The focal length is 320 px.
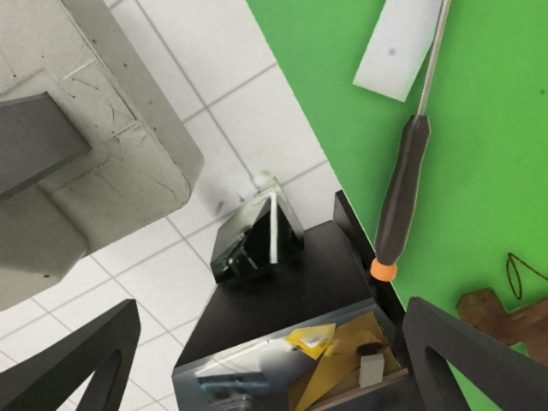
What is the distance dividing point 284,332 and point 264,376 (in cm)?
10.1

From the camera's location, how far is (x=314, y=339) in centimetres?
50.1

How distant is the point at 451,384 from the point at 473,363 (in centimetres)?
2.1

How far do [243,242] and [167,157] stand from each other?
0.29m

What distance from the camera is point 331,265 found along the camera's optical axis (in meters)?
0.68

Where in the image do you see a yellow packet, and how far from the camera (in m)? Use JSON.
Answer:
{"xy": [318, 340], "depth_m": 0.503}

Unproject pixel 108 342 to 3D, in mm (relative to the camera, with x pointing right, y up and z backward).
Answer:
(-44, -37, -86)

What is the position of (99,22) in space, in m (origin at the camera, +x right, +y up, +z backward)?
(-0.333, 0.349, -0.613)

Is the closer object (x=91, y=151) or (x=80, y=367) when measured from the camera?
(x=80, y=367)

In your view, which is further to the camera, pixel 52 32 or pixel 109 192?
pixel 109 192

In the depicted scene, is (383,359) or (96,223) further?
(96,223)

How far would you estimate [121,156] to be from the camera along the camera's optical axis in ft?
2.09

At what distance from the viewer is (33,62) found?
55.9cm

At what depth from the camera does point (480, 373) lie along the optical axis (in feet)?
0.23

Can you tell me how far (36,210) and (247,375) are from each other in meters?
0.51

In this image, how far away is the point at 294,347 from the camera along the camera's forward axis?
20.64 inches

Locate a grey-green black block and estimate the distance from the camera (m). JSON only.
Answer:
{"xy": [279, 229], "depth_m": 0.800}

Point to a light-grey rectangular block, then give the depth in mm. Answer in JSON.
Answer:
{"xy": [366, 375], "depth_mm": 468}

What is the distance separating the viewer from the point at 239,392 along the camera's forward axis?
569mm

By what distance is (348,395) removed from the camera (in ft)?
1.62
